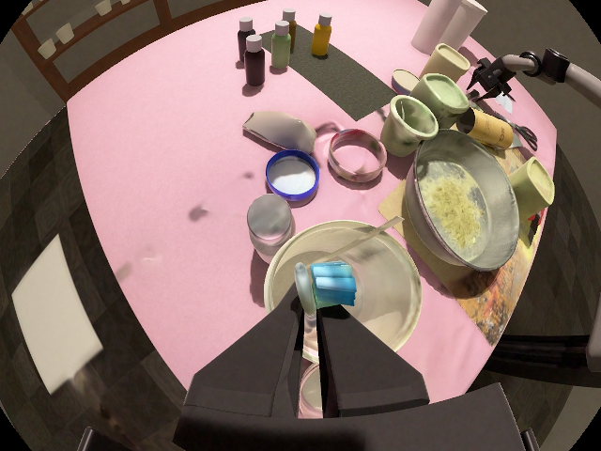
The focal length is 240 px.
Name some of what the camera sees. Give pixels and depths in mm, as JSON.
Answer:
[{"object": "black bottle", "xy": [255, 67], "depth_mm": 333}, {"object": "grey metal bowl", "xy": [452, 150], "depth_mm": 354}, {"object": "yellow bottle", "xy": [324, 26], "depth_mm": 355}, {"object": "pale green round container", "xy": [397, 133], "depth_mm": 313}, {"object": "blue lid", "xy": [300, 178], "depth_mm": 327}]

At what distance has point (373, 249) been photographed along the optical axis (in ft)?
0.73

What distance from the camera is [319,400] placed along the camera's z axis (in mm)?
235

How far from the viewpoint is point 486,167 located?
0.34 meters

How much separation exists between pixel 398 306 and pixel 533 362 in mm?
648

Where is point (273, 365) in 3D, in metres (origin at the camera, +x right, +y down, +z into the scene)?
(-0.006, 0.031, 0.048)

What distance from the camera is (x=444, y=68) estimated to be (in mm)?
367

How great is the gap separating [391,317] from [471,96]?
0.59 meters

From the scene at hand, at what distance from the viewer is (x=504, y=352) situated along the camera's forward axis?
0.48m

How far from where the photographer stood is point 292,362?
3.49 inches

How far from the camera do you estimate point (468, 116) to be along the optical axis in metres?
0.40

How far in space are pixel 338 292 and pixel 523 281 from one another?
1.673 ft

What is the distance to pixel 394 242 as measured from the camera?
0.582 ft

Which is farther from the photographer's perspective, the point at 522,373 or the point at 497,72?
the point at 522,373

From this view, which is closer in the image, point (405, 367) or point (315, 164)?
point (405, 367)

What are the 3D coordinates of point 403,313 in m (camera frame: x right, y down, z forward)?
(0.089, 0.076, 0.188)

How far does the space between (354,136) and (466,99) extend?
0.718 feet

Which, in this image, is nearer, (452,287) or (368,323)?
(368,323)
